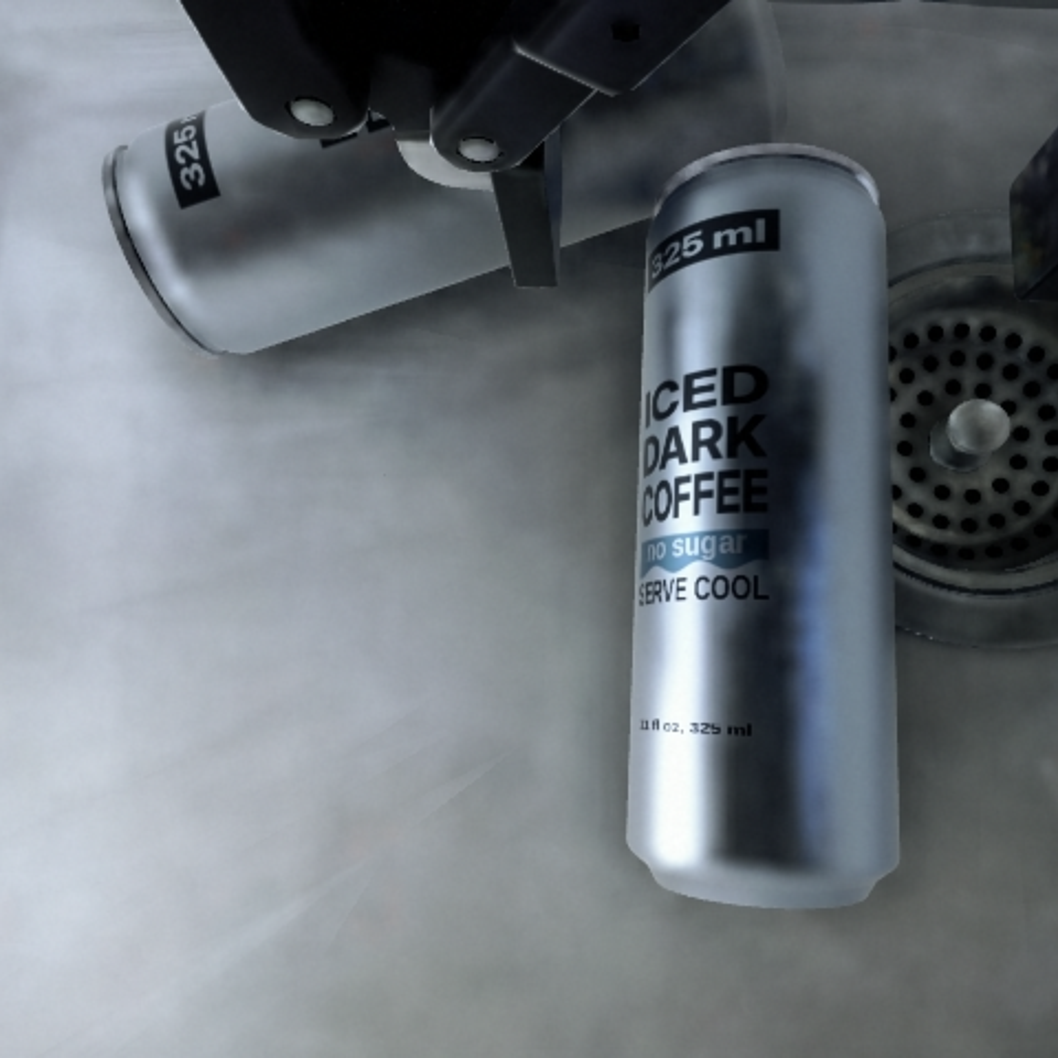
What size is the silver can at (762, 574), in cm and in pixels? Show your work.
Physical size: about 15.5 cm
Edges: (762, 143), (762, 907)
Size in the image = 907 - 143 = 764 px
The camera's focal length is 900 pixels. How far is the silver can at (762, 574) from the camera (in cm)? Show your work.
Distance = focal length * physical size / size in the image = 900 * 15.5 / 764 = 18.3 cm
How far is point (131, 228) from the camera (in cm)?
20.3
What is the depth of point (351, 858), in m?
0.23
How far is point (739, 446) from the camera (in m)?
0.18
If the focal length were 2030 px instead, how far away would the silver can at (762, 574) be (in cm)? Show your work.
Distance = focal length * physical size / size in the image = 2030 * 15.5 / 764 = 41.2 cm
